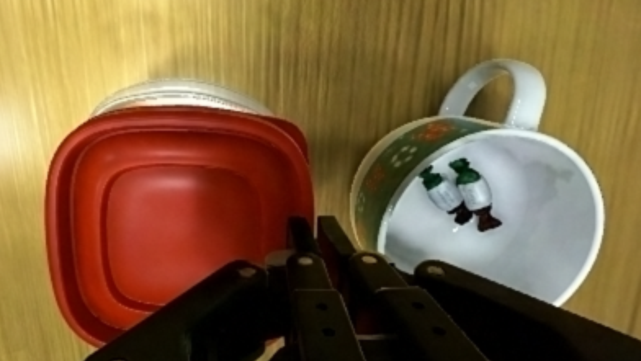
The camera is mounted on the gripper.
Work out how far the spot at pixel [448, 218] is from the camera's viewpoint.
It's roughly 31.8 centimeters from the lens.

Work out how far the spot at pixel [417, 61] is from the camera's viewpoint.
It's roughly 28.5 centimeters from the lens.

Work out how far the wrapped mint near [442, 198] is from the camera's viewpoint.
It's roughly 29.7 centimeters from the lens.

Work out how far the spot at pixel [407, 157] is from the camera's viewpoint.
It's roughly 22.3 centimeters from the lens.

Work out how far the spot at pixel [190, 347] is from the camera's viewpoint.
It's roughly 9.1 centimeters from the lens.

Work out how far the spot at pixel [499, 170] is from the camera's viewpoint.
It's roughly 29.8 centimeters from the lens.

